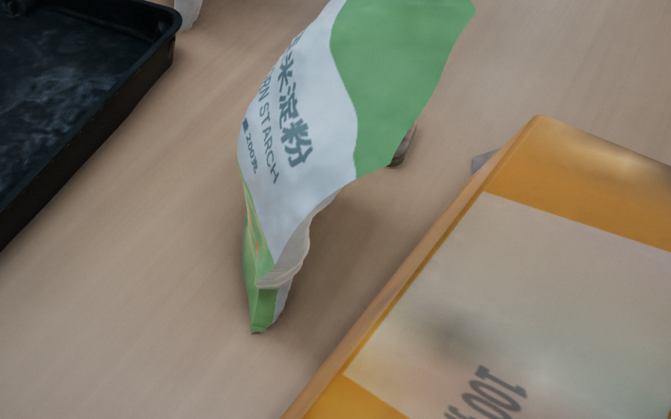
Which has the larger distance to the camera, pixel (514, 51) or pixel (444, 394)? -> Pixel (514, 51)
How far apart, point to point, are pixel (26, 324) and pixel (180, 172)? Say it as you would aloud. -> Fourteen centimetres
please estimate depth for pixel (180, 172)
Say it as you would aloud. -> Forty-four centimetres
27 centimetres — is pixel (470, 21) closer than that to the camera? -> No
